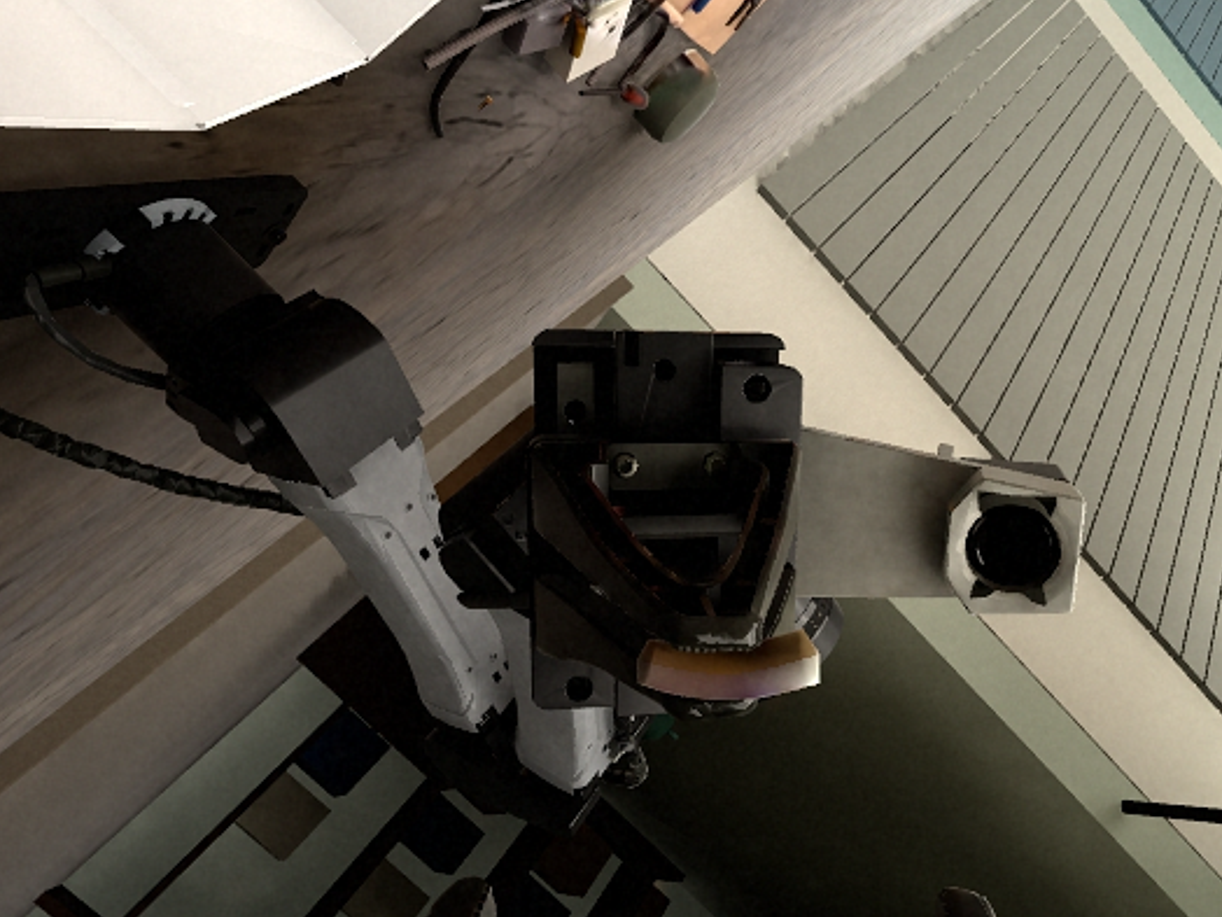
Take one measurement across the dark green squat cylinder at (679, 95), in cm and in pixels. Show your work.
Real span ~ 9.9 cm
Opposite edges: (645, 130), (711, 65)
Span in the image = sqrt((711 - 645)**2 + (130 - 65)**2) = 93 px
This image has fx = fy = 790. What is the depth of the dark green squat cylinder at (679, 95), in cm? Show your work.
Distance from the camera = focal length * real span / span in the image = 790 * 9.9 / 93 = 84.1 cm
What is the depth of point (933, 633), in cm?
197.8
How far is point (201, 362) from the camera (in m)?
0.372
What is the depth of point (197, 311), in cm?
37.3
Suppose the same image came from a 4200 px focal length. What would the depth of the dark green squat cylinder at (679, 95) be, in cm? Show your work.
Distance from the camera = focal length * real span / span in the image = 4200 * 9.9 / 93 = 447.1 cm
